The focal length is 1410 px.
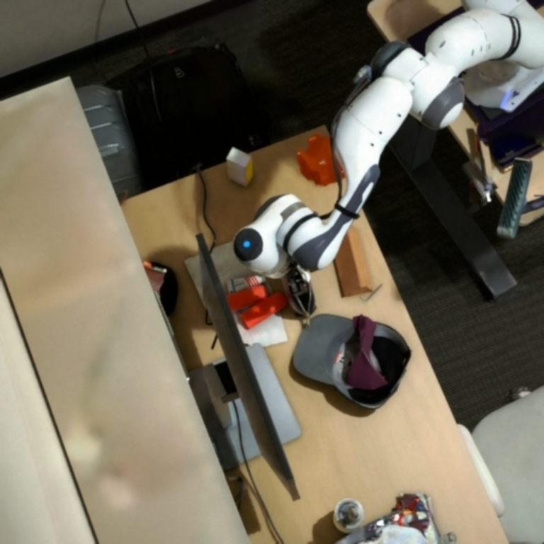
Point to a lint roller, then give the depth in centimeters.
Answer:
(345, 520), 310.5 centimeters

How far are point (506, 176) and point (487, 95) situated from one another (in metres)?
0.203

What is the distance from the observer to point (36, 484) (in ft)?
6.412

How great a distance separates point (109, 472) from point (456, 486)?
3.401 ft

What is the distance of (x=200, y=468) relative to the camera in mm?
2491

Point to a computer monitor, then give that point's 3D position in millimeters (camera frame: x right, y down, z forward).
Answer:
(212, 381), at (-124, 227, 2927)

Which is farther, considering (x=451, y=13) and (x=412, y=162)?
(x=412, y=162)

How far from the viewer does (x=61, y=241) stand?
2613 mm

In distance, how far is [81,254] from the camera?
8.548 feet

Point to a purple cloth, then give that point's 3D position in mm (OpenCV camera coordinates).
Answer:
[364, 377], at (214, 244, 3270)

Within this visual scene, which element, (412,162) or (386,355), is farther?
(412,162)

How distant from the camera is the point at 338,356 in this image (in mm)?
3320

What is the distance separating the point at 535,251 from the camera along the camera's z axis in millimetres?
4191

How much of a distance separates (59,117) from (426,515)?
48.88 inches

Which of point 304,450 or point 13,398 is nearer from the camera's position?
point 13,398

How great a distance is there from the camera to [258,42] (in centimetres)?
439.4

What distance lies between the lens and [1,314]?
2371mm

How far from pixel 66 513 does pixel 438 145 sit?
93.51 inches

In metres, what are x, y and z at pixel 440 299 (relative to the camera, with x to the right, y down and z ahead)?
(0.495, 0.080, 4.153)

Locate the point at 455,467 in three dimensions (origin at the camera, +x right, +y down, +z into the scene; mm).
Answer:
(421, 449, 3246)
